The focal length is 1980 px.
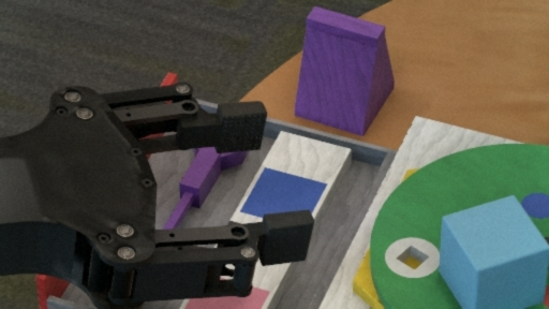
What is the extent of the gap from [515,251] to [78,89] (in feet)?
0.55

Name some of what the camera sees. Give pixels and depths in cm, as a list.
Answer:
- blue building block (499, 259): 71.0 cm
- purple block (354, 57): 92.3 cm

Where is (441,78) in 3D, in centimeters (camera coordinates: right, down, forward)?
(8.1, -3.7, 96.8)

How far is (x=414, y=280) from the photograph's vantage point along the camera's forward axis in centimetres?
74.2

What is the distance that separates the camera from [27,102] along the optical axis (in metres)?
2.12

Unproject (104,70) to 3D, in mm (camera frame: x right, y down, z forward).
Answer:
(-185, -92, 2157)

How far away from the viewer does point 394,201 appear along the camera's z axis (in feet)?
2.54

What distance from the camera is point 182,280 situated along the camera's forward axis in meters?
0.67

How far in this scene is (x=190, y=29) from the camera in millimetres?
2204

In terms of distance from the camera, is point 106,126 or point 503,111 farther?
point 503,111

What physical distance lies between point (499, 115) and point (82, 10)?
133.1 cm

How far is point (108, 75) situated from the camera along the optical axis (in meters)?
2.15

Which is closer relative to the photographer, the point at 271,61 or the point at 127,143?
the point at 127,143

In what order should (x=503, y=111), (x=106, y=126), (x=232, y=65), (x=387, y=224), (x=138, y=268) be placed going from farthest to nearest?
(x=232, y=65) → (x=503, y=111) → (x=387, y=224) → (x=106, y=126) → (x=138, y=268)

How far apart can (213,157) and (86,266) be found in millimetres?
161

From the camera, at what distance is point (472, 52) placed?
3.223ft

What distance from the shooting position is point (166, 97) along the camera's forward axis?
2.370ft

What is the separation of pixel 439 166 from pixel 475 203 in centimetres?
2.4
